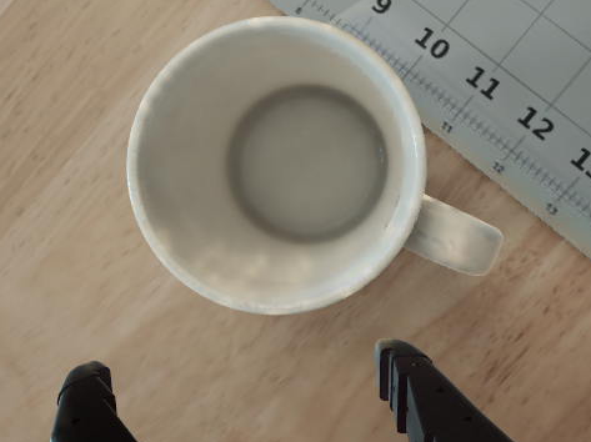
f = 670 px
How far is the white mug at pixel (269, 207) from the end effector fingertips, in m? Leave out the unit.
0.114
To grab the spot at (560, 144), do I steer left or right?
right
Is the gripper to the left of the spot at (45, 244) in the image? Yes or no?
No
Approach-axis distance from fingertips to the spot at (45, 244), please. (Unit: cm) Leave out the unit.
12.7
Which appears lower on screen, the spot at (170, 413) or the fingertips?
The spot at (170, 413)
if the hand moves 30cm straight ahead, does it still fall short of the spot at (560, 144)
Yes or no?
No
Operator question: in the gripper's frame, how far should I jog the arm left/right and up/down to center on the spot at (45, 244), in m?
left by 0.114, down by 0.032
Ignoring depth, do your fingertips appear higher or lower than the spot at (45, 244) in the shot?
Lower
